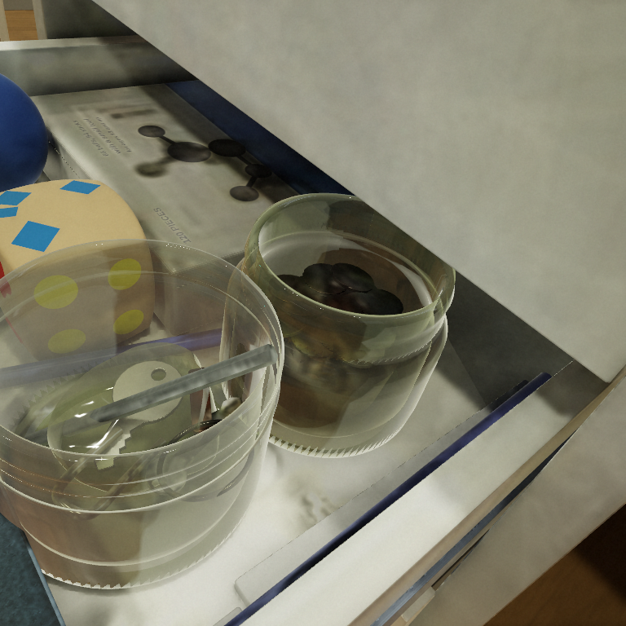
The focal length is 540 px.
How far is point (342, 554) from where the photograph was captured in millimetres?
114

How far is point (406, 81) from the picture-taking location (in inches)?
5.04

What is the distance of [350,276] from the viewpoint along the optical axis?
213mm

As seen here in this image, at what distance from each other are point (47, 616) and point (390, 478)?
11.1cm

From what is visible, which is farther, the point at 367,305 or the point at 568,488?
the point at 367,305

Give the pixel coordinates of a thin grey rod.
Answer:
[191,381]

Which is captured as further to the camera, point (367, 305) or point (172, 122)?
point (172, 122)

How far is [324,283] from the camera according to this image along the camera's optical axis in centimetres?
20.8

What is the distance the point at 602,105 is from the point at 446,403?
0.502ft

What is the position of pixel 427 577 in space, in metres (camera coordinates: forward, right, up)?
(0.150, 0.032, -0.074)

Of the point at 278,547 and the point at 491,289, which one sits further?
the point at 278,547

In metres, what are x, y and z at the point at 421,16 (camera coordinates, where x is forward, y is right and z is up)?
(0.119, 0.024, 0.066)

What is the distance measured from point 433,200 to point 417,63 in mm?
32

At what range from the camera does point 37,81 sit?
0.958 ft

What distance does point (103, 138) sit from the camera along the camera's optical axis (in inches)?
10.64

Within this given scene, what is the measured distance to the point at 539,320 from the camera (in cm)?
12.2

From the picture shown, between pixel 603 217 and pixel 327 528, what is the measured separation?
0.404 ft

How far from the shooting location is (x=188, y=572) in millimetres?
162
